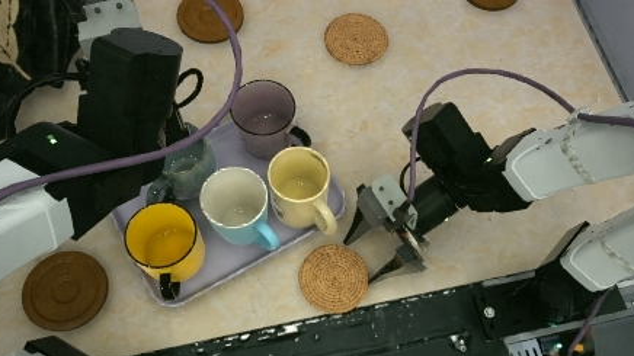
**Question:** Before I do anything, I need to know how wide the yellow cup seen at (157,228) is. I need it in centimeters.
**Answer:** 9.1 centimetres

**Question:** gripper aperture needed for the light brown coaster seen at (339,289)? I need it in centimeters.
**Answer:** 9.7 centimetres

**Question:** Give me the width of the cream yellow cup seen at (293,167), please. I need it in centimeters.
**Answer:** 7.6 centimetres

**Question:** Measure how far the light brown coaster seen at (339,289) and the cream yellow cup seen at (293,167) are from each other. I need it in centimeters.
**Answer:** 18.2 centimetres

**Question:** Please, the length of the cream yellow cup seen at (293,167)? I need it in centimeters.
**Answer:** 11.3 centimetres

